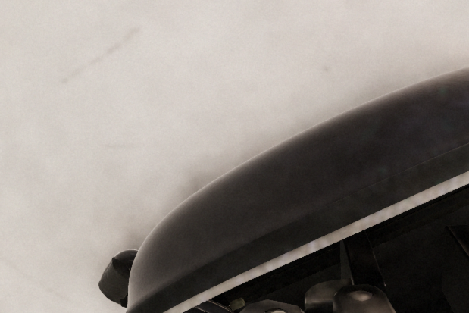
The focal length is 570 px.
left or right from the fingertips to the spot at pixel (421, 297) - Right.
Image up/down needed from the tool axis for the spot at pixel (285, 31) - Up.
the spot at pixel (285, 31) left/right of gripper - Left.
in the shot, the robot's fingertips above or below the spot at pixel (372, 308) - Above.
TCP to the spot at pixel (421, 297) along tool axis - 2.9 centimetres.
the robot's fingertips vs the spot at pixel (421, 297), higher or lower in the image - Higher.
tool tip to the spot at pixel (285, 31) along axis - 3.5 centimetres.
